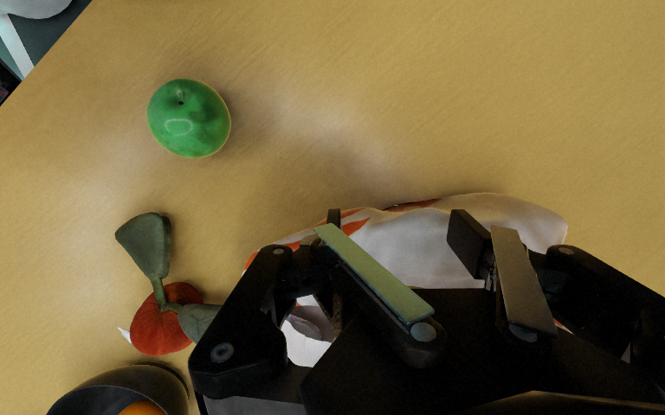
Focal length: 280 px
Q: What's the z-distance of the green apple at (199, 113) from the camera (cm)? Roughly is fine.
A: 28 centimetres
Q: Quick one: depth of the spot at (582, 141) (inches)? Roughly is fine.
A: 14 inches
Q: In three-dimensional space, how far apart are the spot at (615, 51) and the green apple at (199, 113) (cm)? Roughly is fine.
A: 49 centimetres
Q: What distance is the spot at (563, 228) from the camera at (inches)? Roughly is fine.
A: 11 inches
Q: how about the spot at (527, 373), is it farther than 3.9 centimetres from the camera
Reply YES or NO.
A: YES
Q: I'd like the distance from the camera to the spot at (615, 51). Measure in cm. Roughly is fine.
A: 34 centimetres
